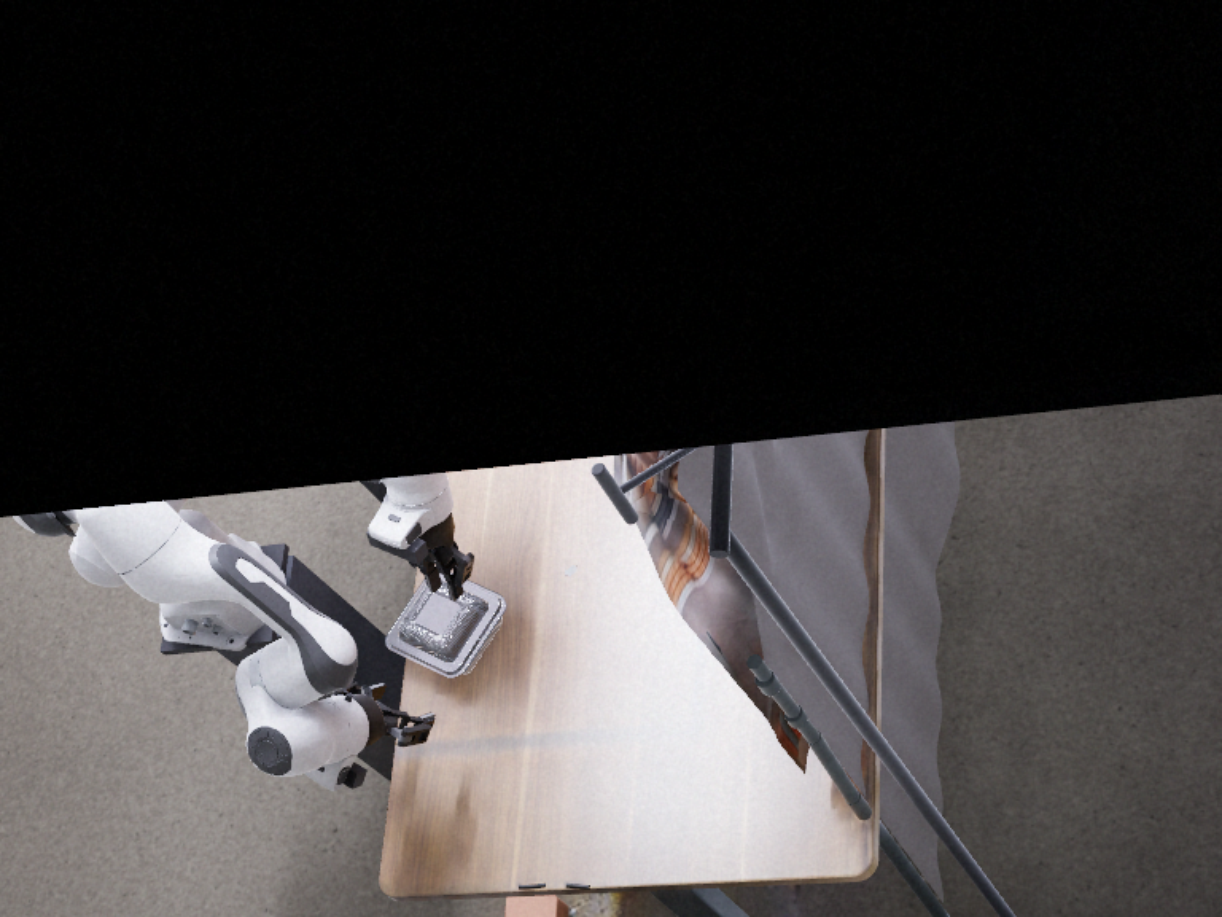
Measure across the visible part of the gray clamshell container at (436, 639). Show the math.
Physical size ~ 13.7 cm
Edges: (407, 604), (486, 647)
Size in the image = sqrt((486 - 407)**2 + (647 - 604)**2) = 90 px
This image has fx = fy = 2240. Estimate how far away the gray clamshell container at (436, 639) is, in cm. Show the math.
Distance from the camera = focal length * physical size / size in the image = 2240 * 13.7 / 90 = 341.0 cm
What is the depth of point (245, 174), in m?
1.785
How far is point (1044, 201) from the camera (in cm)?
150.7
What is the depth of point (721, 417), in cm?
153.1
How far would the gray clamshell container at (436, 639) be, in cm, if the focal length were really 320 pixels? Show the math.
Distance from the camera = focal length * physical size / size in the image = 320 * 13.7 / 90 = 48.7 cm
